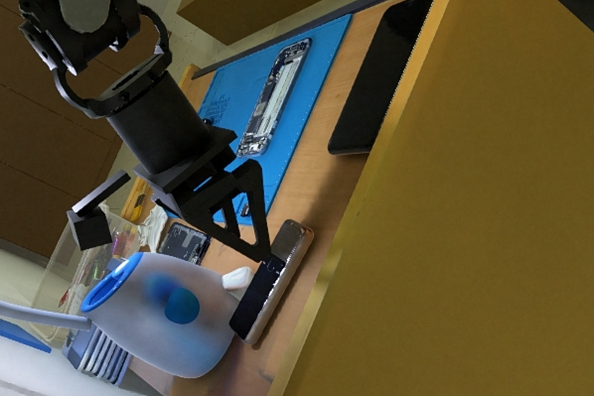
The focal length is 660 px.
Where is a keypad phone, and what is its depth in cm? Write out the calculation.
Pixel: (280, 271)
Endpoints: (239, 337), (301, 224)
Apparent size = √((301 - 239)² + (337 - 224)²) = 129 px
Actual size ≈ 10.8 cm
Depth = focal length × actual size / apparent size = 660 × 10.8 / 129 = 55.3 cm
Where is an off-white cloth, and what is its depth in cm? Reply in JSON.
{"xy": [151, 221], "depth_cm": 88.0}
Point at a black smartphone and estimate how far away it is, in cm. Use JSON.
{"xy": [369, 116], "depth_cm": 53.0}
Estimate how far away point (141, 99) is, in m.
0.460
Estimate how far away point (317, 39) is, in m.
0.690
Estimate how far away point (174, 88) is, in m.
0.475
